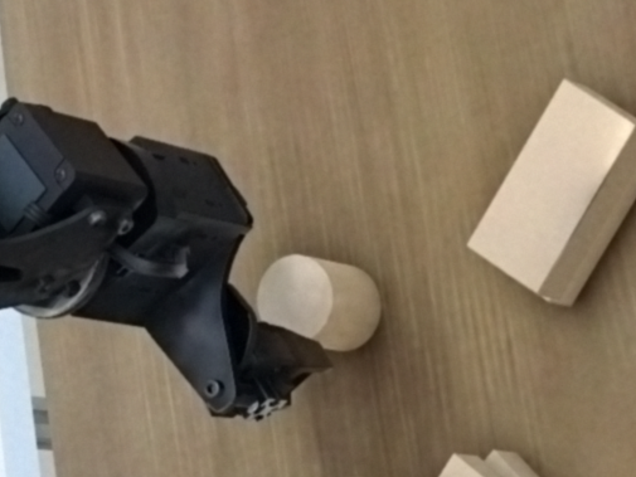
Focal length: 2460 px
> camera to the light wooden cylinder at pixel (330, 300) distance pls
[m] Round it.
roughly 0.78 meters
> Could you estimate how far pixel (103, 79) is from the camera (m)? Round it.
roughly 0.88 meters
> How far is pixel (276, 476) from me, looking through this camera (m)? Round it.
roughly 0.82 meters
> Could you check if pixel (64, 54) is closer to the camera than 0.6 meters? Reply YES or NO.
NO
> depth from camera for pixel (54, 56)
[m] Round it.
roughly 0.89 meters
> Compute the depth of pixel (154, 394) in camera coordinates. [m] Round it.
roughly 0.85 meters
